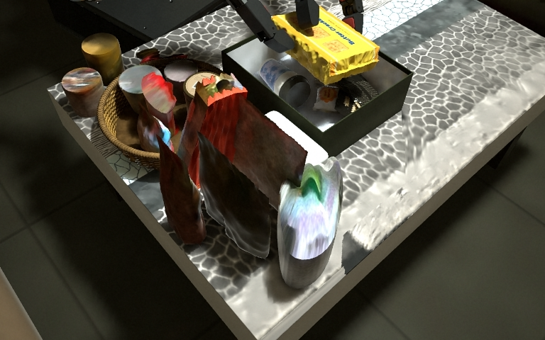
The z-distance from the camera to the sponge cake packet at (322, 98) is 114 cm.
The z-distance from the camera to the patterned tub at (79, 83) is 109 cm.
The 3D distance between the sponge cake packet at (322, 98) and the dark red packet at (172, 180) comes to 48 cm.
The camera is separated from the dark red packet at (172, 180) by 81 cm.
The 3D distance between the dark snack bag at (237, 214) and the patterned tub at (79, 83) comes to 53 cm.
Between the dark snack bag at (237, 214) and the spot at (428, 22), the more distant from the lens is the spot at (428, 22).
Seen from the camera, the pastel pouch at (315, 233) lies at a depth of 83 cm.
